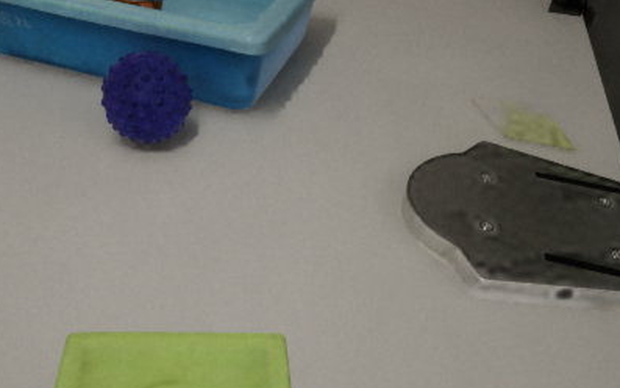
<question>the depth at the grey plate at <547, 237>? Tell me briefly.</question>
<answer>Maybe 48.5cm.</answer>
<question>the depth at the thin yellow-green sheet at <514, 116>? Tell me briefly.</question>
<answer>Maybe 67.1cm.</answer>
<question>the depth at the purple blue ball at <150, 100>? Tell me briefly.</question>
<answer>Maybe 51.1cm.</answer>
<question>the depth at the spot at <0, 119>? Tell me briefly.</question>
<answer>Maybe 56.6cm.</answer>
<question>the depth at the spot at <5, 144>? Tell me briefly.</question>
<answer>Maybe 53.5cm.</answer>
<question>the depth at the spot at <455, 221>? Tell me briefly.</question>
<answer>Maybe 48.8cm.</answer>
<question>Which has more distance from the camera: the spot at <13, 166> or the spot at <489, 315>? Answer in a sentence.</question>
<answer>My answer is the spot at <13, 166>.</answer>
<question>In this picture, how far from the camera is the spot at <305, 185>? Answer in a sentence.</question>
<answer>It's roughly 53.8cm from the lens.</answer>
